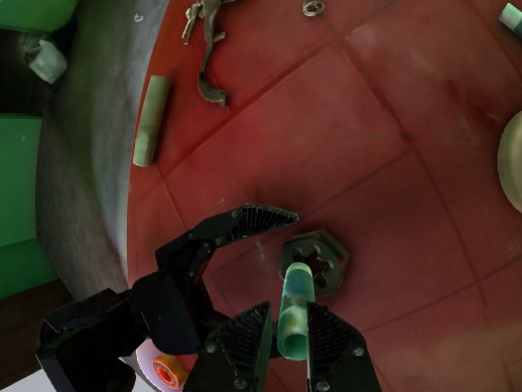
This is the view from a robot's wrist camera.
What's the camera depth reading for the short pale green pipe seen at (156, 108)?
(a) 510 millimeters (b) 257 millimeters
Answer: (b) 257 millimeters
How far ahead of the fingertips is the hexagonal threading die, measured along the gripper's pointing direction?
(a) 68 millimeters (b) 132 millimeters (c) 256 millimeters
Answer: (a) 68 millimeters
how far is the hand from the short pipe seen at (512, 20) at the finger tips
(a) 136 millimeters (b) 66 millimeters (c) 572 millimeters (d) 279 millimeters
Answer: (d) 279 millimeters
